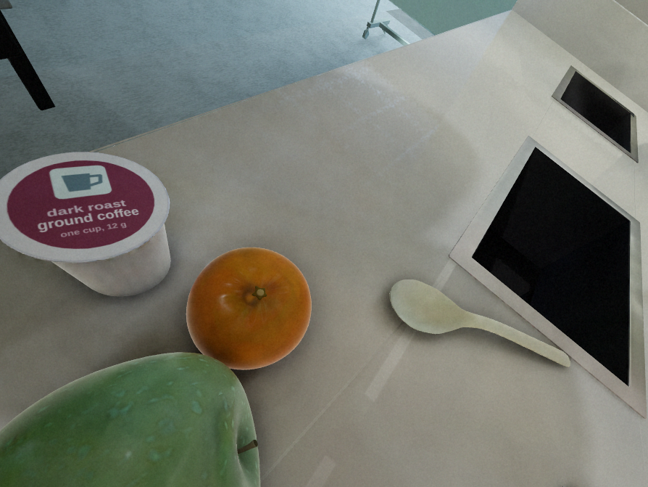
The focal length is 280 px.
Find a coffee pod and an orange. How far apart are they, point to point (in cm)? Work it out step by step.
Coffee pod: at (106, 237), depth ≈ 9.9 cm
Orange: at (259, 303), depth ≈ 10.9 cm
Difference across the image ≈ 5.5 cm
Depth difference = 10.9 - 9.9 = 1.0 cm
Straight-line distance = sqrt(difference across the image^2 + depth difference^2) = sqrt(5.5^2 + 1.0^2) = 5.6 cm
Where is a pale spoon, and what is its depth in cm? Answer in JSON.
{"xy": [424, 316], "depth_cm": 18.3}
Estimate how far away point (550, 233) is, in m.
0.428
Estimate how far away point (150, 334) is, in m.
0.129
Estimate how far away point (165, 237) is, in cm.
12.8
